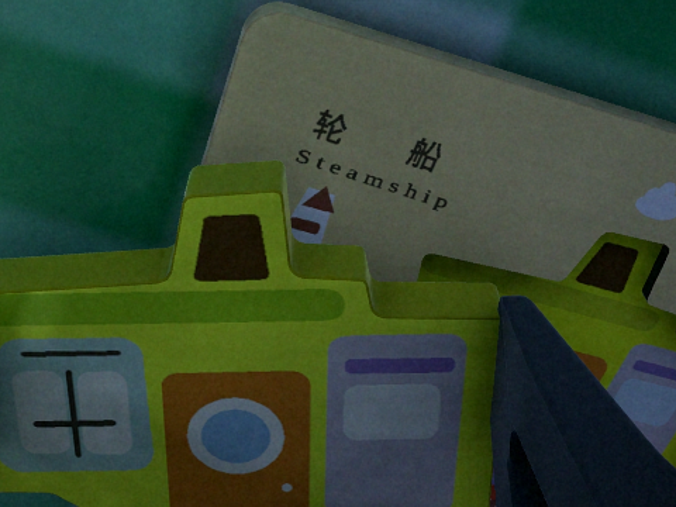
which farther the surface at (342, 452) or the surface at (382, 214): the surface at (382, 214)
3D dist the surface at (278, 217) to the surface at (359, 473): 0.036 m
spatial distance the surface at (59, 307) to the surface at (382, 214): 0.057 m
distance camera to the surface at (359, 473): 0.130 m
